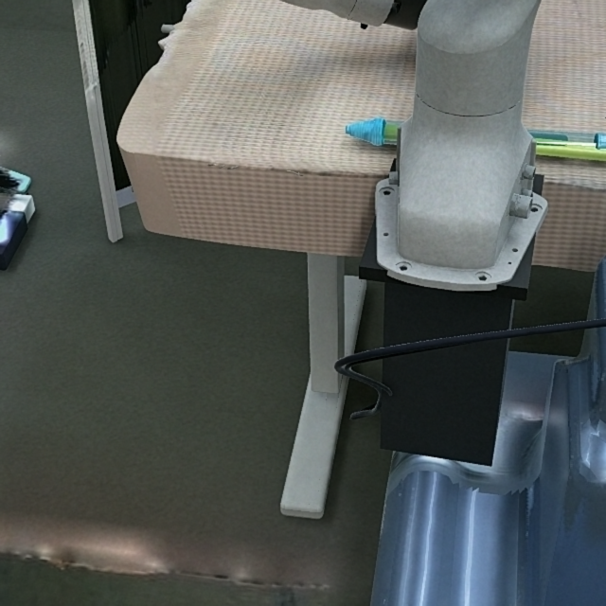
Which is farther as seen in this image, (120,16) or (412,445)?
(120,16)

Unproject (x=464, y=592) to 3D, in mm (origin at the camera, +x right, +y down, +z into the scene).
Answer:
(183, 328, 1302)

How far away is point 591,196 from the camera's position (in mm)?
1304

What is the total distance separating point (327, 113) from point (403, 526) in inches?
20.17

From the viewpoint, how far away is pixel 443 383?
1.344 meters

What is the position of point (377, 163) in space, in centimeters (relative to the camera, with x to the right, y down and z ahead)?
(8.6, -16.2, 133.5)

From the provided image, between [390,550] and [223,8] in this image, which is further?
[223,8]

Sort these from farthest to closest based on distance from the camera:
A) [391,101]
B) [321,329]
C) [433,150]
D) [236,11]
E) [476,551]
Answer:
1. [321,329]
2. [236,11]
3. [391,101]
4. [476,551]
5. [433,150]

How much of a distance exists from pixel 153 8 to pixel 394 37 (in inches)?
30.91

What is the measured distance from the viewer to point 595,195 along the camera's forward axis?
51.23 inches

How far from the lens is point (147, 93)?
1.470 meters

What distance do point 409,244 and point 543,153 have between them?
0.861ft

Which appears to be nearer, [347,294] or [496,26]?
[496,26]

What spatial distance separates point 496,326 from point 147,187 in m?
0.460

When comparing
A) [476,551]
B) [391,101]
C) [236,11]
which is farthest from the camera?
[236,11]

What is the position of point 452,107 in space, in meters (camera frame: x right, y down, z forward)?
(0.146, -0.192, 1.126)

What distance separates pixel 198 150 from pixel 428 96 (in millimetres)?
339

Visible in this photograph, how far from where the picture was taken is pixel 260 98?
1.452m

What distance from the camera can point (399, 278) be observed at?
1158 mm

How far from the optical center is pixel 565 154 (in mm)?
1314

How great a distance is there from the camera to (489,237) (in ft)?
3.715

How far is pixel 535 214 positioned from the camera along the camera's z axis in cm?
122.1

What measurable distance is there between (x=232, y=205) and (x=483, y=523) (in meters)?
0.487
